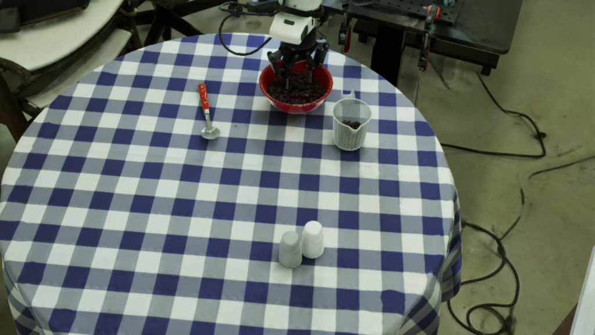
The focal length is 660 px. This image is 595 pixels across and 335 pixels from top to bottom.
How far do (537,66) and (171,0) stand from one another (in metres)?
1.508

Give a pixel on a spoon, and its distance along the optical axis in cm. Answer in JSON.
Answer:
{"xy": [212, 133], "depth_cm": 142.7}

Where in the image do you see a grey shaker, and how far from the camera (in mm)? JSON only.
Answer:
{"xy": [290, 257], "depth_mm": 1191}

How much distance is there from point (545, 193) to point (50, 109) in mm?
1659

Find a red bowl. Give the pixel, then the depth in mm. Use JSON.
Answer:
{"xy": [326, 79], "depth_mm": 1488}

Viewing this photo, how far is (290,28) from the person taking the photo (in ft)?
4.189

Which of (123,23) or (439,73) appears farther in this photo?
(439,73)

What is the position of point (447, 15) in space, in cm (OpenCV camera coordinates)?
(36.1, -36.6, 159.3)

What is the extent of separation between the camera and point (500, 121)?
8.305 feet

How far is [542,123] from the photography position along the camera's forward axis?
253.0 centimetres

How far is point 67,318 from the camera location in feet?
3.739

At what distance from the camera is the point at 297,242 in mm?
1173

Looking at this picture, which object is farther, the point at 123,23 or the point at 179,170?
the point at 123,23

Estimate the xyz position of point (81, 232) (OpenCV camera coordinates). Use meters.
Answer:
(-0.410, 0.124, 1.255)

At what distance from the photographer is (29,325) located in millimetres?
1360

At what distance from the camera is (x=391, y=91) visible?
5.034 feet

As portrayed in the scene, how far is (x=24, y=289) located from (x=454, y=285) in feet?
3.132

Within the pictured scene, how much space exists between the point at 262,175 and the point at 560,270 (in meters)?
1.216

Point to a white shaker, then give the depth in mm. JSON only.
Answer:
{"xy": [311, 234], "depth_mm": 1186}

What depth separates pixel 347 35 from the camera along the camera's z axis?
1730 millimetres

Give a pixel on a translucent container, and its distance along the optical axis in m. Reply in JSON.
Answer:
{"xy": [346, 112], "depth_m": 1.415}

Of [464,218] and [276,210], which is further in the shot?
[464,218]
